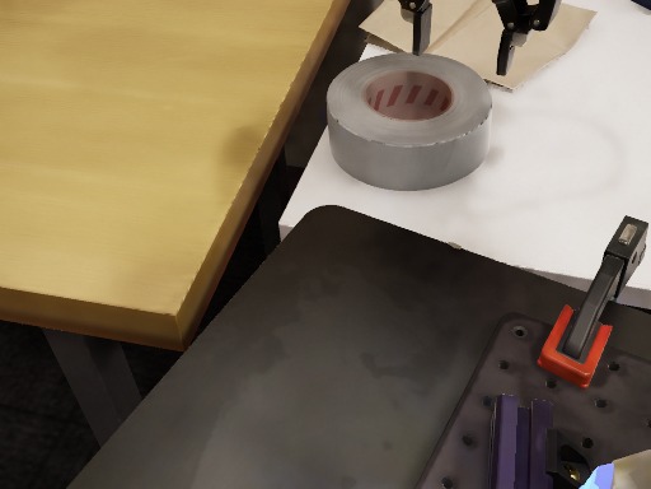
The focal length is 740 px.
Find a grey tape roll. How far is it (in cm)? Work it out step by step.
Pixel: (383, 97)
Endpoints: (328, 121), (490, 121)
Apparent size = 490 − 328 = 162 px
Physical size ≈ 13.8 cm
Depth = focal length × physical size ÷ apparent size = 740 × 13.8 ÷ 162 = 63.0 cm
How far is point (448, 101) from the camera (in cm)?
67.3
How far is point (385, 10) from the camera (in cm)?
83.3
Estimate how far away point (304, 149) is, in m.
1.621
